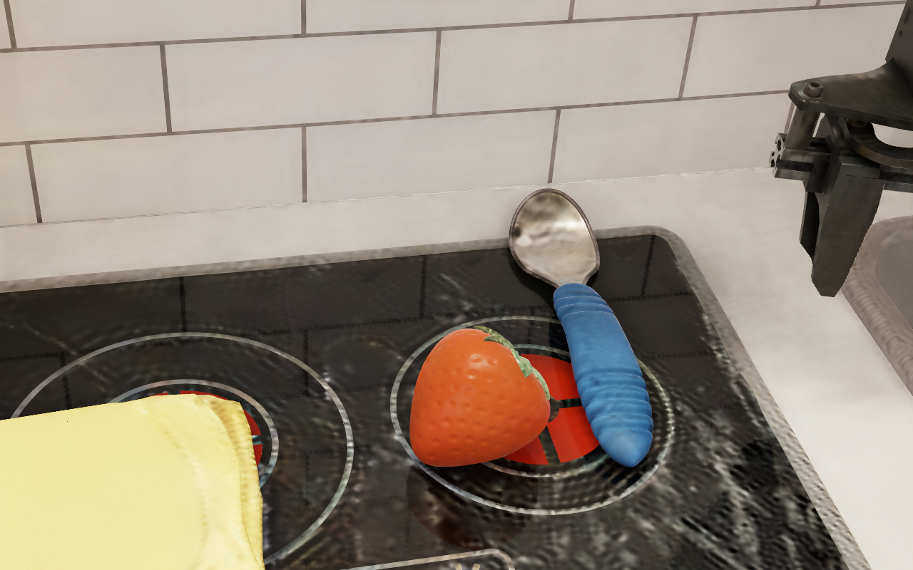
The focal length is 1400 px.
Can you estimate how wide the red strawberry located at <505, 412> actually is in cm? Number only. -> 4.1
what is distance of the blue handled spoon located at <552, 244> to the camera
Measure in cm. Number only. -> 51.8
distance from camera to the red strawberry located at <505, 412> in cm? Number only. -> 40.7
